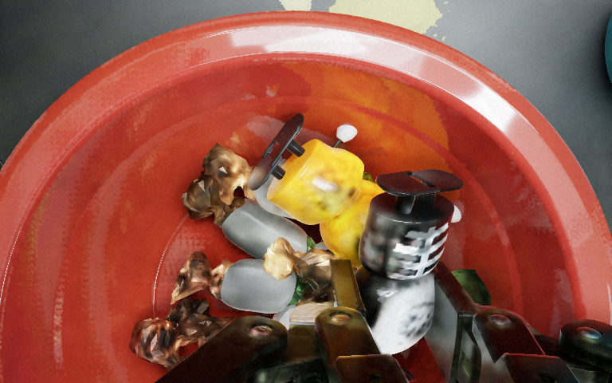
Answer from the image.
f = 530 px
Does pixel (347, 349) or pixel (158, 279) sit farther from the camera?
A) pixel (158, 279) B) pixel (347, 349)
A) pixel (158, 279)

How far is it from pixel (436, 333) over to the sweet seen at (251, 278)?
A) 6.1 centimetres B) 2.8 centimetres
A) 6.1 centimetres

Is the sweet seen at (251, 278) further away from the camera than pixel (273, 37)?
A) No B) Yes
B) Yes

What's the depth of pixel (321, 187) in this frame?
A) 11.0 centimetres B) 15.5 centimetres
B) 15.5 centimetres

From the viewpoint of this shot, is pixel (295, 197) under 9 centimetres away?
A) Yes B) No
B) No

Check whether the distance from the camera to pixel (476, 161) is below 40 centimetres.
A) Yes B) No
A) Yes

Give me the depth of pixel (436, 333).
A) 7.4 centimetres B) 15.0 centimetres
B) 15.0 centimetres

